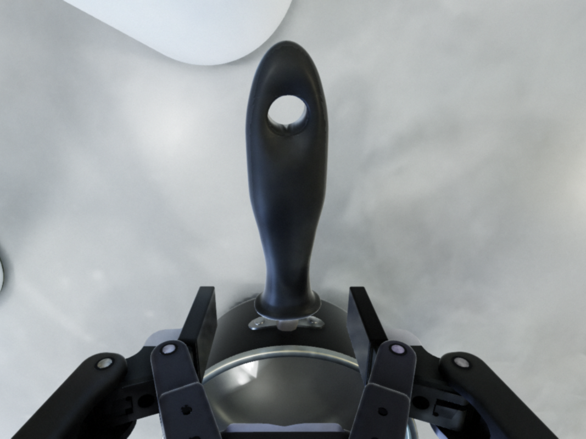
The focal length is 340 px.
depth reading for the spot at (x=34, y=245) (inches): 10.2
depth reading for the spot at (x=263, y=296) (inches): 7.4
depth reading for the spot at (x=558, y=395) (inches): 12.7
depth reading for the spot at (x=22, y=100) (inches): 9.0
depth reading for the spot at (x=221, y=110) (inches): 9.4
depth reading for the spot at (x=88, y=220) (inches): 10.1
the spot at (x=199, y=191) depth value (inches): 10.0
